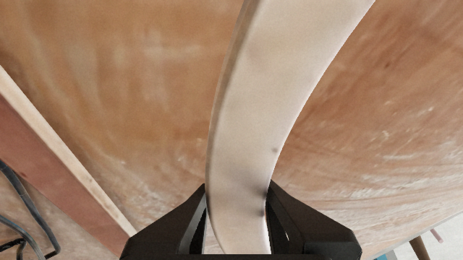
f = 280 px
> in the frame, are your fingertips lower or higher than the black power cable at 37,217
In the frame, the fingertips appear higher than the black power cable at 37,217.
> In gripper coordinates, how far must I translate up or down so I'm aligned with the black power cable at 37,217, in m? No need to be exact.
It's 0.15 metres down in the gripper's frame.
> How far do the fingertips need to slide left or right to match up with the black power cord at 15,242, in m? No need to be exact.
It's 0.30 metres left.
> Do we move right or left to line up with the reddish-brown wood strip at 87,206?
For the reddish-brown wood strip at 87,206, it's left.
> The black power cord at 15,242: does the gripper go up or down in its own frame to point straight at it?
It's down in the gripper's frame.
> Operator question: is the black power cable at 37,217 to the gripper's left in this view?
Yes
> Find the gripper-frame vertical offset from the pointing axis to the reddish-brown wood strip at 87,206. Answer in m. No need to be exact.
You'd move 0.11 metres down.
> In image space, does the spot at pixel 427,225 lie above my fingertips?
No.
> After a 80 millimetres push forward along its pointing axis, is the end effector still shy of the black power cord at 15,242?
Yes
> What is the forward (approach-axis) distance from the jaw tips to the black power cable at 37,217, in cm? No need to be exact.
14 centimetres in the pointing direction.
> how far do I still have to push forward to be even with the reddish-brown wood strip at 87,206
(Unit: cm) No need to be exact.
11 centimetres along the approach axis.
